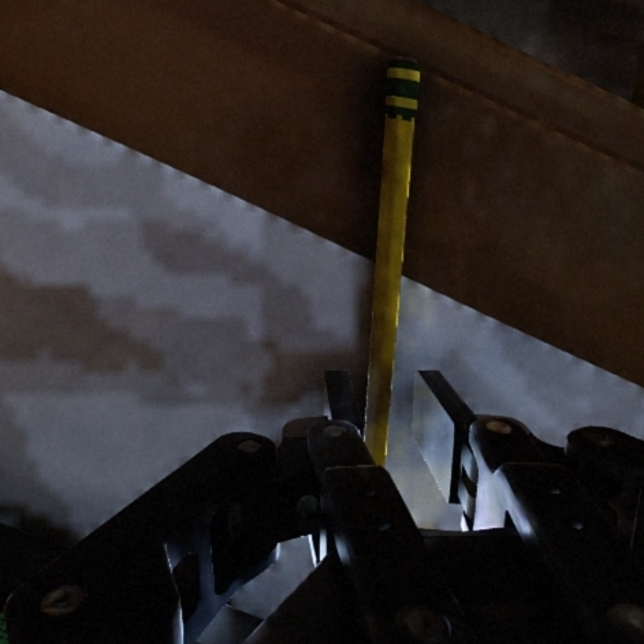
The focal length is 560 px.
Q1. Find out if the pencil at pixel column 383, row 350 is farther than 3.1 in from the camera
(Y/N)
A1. Y.

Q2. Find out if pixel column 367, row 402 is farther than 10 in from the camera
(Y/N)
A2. N.

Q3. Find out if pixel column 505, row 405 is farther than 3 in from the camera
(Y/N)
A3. Y.

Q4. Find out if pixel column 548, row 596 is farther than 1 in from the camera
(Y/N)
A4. Y.

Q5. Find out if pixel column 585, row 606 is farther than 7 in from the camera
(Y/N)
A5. N.

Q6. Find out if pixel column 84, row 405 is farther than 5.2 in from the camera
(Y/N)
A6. Y.

